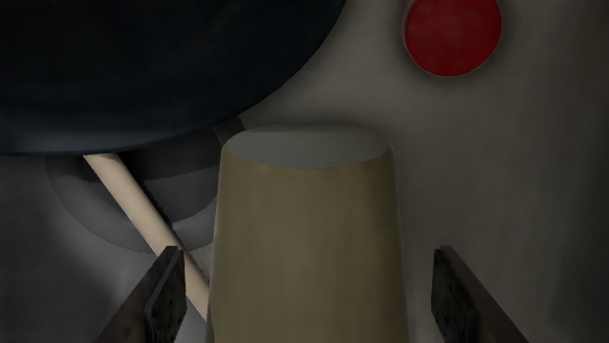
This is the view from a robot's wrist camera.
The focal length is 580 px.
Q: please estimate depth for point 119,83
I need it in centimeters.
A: Depth: 22.1 cm.
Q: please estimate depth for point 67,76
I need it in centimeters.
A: Depth: 22.0 cm.
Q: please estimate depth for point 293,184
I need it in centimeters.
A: Depth: 17.6 cm.
